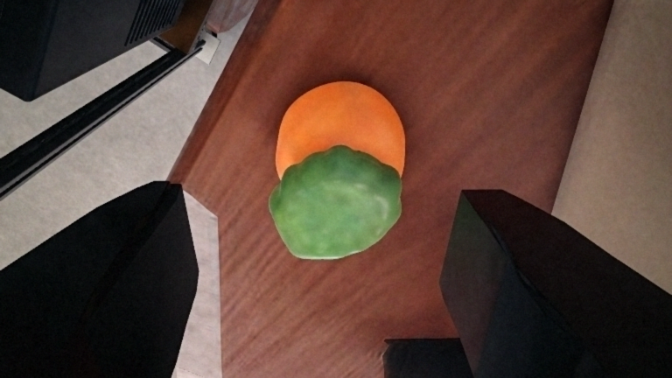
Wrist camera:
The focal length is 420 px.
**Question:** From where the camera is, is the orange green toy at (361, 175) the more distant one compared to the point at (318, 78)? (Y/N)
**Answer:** N

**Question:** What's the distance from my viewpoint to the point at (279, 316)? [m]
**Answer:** Roughly 0.177 m from the viewpoint.

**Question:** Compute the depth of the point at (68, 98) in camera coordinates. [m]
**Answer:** Around 0.843 m.

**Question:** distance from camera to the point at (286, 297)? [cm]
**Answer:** Depth: 17.1 cm.

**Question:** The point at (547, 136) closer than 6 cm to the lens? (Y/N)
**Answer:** N

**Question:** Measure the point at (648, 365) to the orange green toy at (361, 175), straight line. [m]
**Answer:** Somewhere around 0.061 m.

